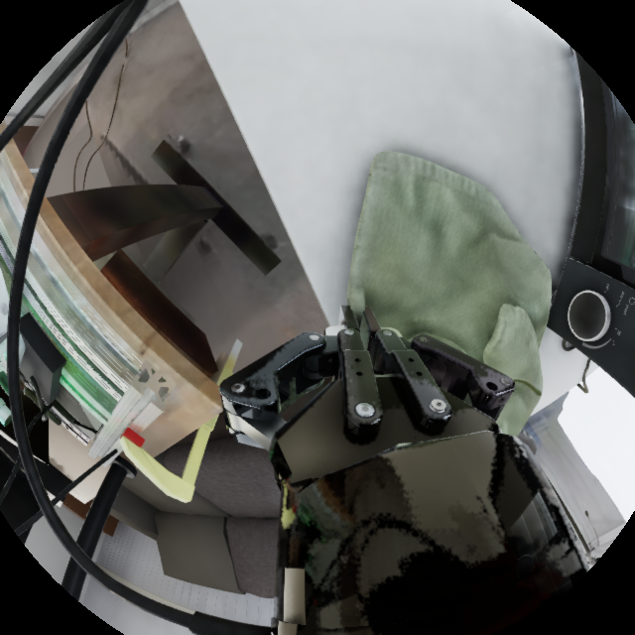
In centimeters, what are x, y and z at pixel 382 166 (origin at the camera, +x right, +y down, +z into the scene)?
(4.0, -9.2, 13.4)

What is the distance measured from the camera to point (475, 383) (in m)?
0.093

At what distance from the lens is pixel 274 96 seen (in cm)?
12.4

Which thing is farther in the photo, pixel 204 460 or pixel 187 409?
pixel 204 460

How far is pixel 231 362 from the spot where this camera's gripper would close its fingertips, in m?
0.329

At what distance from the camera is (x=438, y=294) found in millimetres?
178

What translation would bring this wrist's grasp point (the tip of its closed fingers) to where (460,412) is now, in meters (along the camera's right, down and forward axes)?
(0.028, 0.034, -0.095)

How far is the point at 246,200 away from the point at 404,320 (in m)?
0.821

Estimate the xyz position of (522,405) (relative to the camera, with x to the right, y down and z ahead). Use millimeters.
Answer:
(191, 82, 175)

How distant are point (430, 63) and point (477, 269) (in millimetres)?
166

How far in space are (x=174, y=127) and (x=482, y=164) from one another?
1.039m

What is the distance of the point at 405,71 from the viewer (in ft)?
0.369

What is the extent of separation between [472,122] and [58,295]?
37.2cm

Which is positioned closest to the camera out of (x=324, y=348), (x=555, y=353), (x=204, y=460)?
(x=324, y=348)

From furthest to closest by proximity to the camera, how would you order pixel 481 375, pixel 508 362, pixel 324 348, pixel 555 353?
pixel 555 353 → pixel 508 362 → pixel 324 348 → pixel 481 375

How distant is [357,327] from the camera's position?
13.8 centimetres

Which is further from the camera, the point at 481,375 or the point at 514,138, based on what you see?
the point at 514,138

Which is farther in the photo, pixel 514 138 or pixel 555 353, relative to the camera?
pixel 555 353

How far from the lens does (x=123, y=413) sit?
0.194m

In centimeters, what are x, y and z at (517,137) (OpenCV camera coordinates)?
(16.3, -14.7, 12.6)

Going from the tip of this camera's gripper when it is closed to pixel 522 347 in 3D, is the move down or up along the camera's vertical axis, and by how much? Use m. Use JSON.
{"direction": "down", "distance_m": 0.022}

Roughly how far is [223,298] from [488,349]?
0.974 meters

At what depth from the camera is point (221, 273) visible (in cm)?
93.9

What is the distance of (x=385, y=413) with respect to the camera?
0.264ft

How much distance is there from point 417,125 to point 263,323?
0.965m

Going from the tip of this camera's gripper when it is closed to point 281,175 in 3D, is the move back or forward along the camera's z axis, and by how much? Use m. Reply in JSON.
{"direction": "back", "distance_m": 0.024}

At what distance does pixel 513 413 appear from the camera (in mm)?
177
